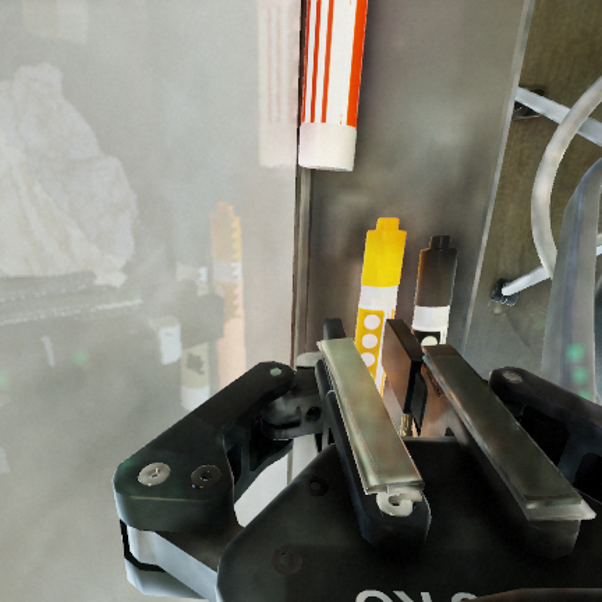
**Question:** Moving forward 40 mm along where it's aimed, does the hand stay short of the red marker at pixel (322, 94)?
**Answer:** no

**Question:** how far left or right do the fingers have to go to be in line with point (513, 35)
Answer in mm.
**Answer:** 47 to the right

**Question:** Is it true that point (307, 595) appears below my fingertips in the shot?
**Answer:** yes

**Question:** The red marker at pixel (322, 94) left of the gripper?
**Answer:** yes

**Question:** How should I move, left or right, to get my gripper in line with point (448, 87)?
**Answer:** right

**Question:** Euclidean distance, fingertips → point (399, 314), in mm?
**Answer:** 32

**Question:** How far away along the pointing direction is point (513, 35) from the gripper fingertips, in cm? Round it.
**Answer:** 1

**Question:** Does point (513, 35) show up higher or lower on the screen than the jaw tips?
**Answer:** higher

